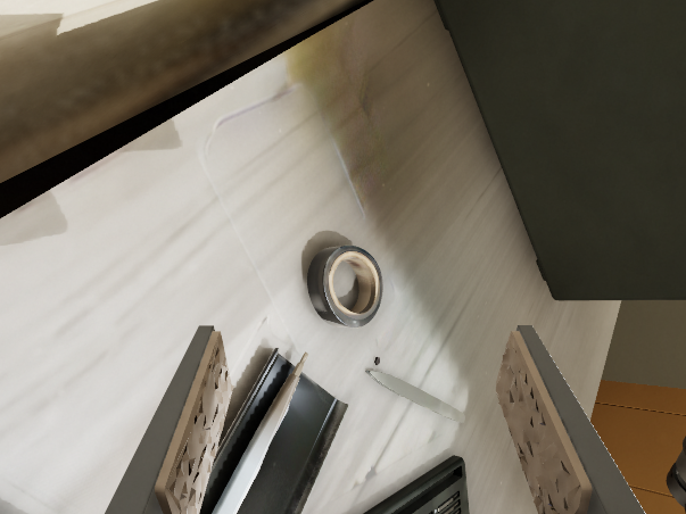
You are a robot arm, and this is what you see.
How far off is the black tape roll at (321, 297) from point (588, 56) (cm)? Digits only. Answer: 28.2
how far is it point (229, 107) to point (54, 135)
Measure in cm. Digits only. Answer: 51.4
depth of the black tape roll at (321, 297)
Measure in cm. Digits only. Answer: 26.0
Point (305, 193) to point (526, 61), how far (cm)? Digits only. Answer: 23.5
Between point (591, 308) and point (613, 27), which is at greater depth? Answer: point (591, 308)
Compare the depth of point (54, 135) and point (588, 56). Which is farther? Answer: point (54, 135)
